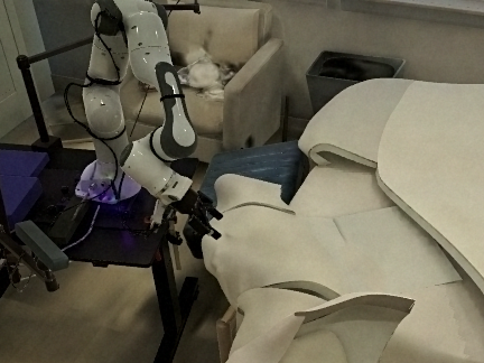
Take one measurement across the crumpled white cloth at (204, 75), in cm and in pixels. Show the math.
Real size ≈ 19.2 cm
Endpoints: (196, 95), (211, 62)
Apparent size = √((211 − 196)² + (95 − 62)²) = 36 px
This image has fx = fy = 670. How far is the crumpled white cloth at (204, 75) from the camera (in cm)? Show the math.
Depth = focal length × real size ÷ apparent size = 670 × 19.2 ÷ 36 = 357.3 cm
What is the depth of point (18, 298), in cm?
306.4
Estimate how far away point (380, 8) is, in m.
3.408
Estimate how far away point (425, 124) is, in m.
2.725
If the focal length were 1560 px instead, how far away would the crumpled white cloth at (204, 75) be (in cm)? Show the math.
Depth = focal length × real size ÷ apparent size = 1560 × 19.2 ÷ 36 = 832.0 cm
